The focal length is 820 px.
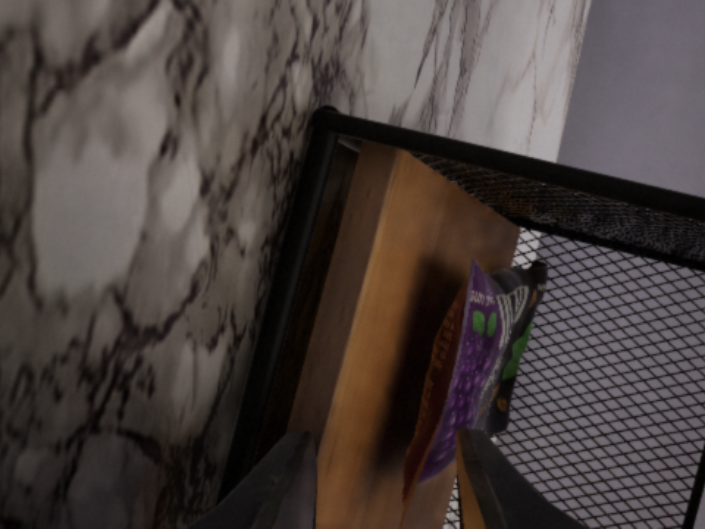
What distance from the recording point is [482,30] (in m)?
0.24

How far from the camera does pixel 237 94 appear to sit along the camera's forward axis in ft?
0.42

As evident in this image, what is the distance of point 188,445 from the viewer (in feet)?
0.47

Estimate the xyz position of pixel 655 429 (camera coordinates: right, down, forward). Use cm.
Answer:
(16.9, 9.2, 44.7)

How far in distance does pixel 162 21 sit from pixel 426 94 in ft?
0.37

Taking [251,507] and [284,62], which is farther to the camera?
[284,62]

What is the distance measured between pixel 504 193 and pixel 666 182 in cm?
23.2

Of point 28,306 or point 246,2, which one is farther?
point 246,2

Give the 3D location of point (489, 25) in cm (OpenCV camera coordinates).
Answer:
(4.2, -7.3, 24.6)

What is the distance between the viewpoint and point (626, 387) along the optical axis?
44.8 cm

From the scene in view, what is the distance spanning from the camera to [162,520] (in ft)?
0.47

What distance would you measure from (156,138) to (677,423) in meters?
0.40

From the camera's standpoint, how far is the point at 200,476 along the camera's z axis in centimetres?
15.1

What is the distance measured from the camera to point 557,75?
0.36 meters

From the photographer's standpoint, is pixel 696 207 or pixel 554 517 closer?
pixel 554 517

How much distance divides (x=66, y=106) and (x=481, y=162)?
7.1 centimetres

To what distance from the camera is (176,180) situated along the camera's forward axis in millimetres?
121
